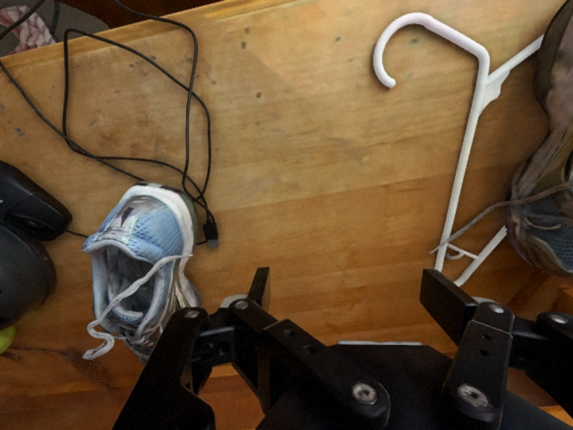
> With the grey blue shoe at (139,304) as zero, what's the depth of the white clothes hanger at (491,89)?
Estimated -4.4 in.
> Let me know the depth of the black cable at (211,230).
About 12.5 in from the camera.
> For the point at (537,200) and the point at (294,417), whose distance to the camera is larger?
That would be the point at (537,200).
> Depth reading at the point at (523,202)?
10.4 in or so.
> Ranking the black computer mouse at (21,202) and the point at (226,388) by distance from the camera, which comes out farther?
The point at (226,388) is deeper.
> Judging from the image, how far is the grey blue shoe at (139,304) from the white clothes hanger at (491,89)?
18.5 in
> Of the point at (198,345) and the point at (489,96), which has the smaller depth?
The point at (198,345) is in front.
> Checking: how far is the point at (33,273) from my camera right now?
It's 13.0 in away.
